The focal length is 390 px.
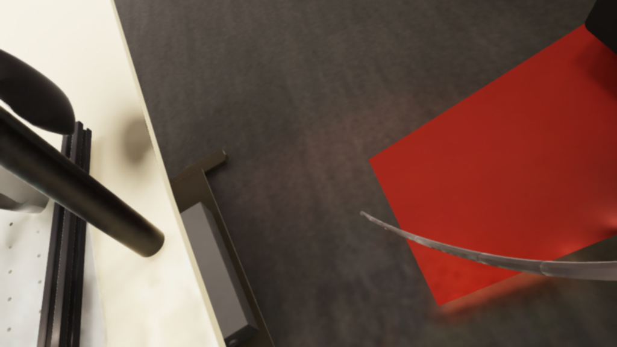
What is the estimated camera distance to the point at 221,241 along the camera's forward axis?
1320 mm

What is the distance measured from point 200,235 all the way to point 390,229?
1125mm

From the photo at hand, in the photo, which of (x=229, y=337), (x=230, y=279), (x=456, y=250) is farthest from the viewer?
(x=230, y=279)

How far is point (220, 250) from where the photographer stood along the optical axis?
4.047ft

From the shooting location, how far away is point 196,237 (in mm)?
1281

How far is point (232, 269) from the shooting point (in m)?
1.25

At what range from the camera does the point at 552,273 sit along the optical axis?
0.09 meters

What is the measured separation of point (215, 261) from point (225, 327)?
8.17 inches

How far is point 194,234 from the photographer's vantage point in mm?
1289

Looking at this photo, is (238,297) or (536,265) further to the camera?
(238,297)

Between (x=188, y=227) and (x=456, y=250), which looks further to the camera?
(x=188, y=227)

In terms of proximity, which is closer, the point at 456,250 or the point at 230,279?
the point at 456,250

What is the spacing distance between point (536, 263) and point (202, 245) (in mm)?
1247

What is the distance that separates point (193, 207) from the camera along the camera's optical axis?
53.25 inches

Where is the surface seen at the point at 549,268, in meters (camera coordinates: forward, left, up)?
(0.087, -0.054, -0.021)

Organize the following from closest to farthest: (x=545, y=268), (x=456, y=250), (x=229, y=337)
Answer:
(x=545, y=268)
(x=456, y=250)
(x=229, y=337)

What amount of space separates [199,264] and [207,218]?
0.546 feet

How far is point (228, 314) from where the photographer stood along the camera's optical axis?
1.11m

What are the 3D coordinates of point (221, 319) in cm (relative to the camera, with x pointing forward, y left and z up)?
(110.2, 24.8, -41.6)

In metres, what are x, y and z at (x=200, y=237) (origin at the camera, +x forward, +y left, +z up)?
(1.276, 0.354, -0.209)

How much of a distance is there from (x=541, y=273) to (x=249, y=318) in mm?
1117

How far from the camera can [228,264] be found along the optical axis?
122.9cm

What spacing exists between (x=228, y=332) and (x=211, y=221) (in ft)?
1.31
